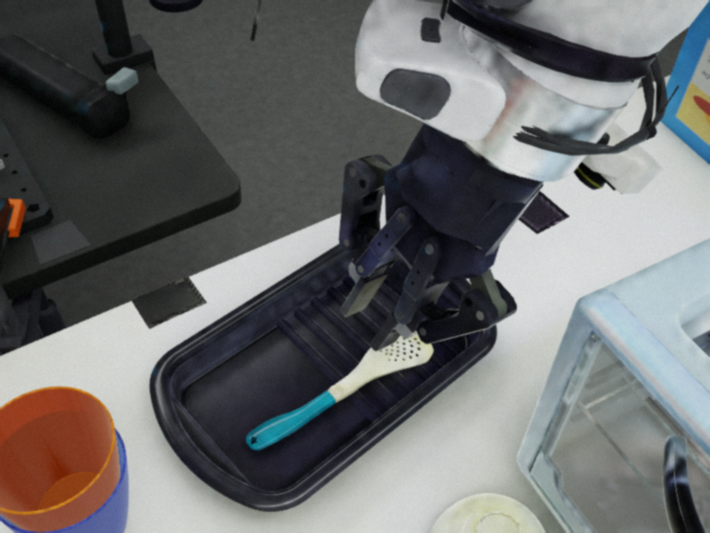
**Give me the range from the camera to the skimmer near 373,365. Measure in centimeters. Roughly is fine.**
59 centimetres

**Depth to the spot at 569,380, please. Measure in centimeters. Roughly is fine.**
43 centimetres

**Is the spot at 433,189 at a shallower depth than the spot at 162,46? Yes or no?**
yes

**Camera-wise, the spot at 395,474 or the spot at 91,303, which is closer?**
the spot at 395,474

**Let me know the depth of the spot at 238,442. Measure in centimeters. Roughly is fine.**
56 centimetres

**Any idea how far the skimmer near 373,365 is from the spot at 569,380? Measure in centimeters. Roughly is fine.**
19 centimetres

**depth of the spot at 440,15
Measure in centimeters. Roughly is fine.**
39 centimetres

**Distance of the spot at 238,442 relative to the spot at 162,46? Measure in centimeters. Roughly is fine.**
191 centimetres

